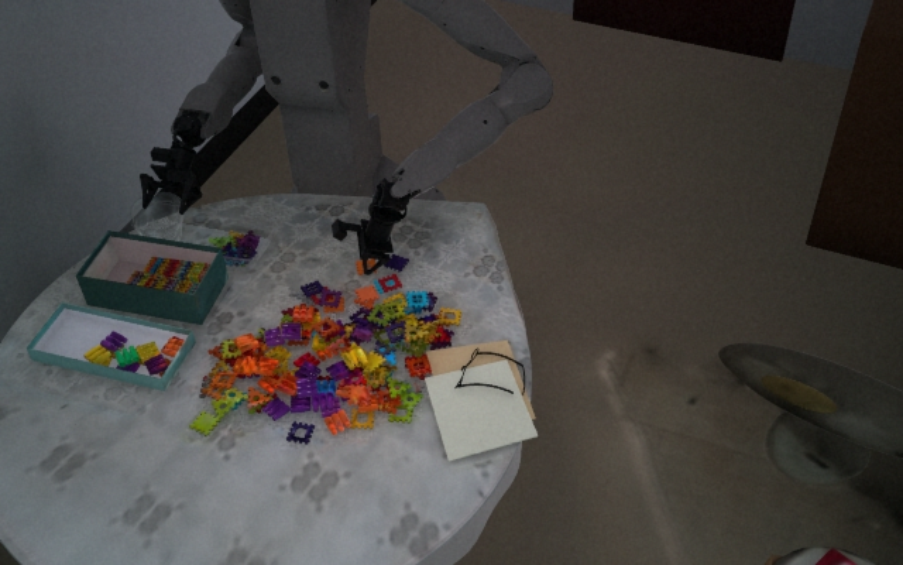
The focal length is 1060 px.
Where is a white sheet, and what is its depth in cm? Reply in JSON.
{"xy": [493, 423], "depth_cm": 216.2}
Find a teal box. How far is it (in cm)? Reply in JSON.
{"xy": [105, 274], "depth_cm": 250.6}
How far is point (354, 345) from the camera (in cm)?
230.3
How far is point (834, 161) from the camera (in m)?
3.299
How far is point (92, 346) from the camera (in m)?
2.357
